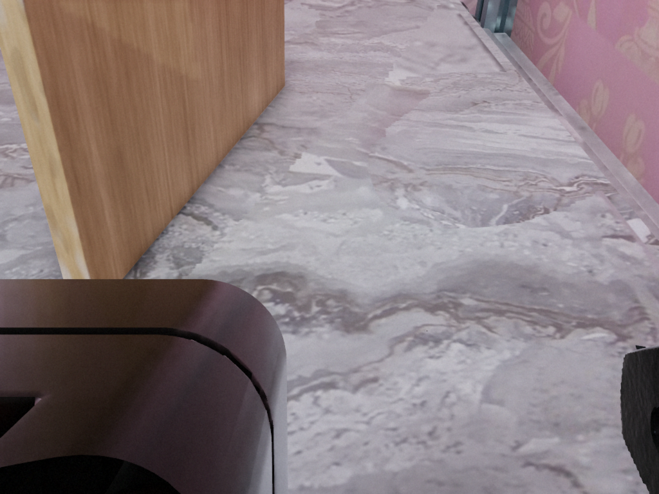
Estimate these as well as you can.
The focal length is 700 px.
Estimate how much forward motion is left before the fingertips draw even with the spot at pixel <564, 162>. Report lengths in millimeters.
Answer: Around 250 mm to go.
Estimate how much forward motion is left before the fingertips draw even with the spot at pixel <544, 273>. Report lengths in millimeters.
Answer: Around 173 mm to go.
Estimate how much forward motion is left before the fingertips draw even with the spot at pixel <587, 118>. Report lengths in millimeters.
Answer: Around 385 mm to go.
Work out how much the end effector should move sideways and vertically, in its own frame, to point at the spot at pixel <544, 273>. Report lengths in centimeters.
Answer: It's 9.0 cm right and 1.9 cm down.
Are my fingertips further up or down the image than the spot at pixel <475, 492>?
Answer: In the image, the fingertips appear further up.
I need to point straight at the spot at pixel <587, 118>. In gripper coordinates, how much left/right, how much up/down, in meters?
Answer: It's 0.181 m right and 0.045 m up in the gripper's frame.
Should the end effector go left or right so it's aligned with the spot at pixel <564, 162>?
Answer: Pretty sure it's right.
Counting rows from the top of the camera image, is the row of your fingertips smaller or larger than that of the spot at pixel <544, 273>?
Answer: The row number is larger for the fingertips.
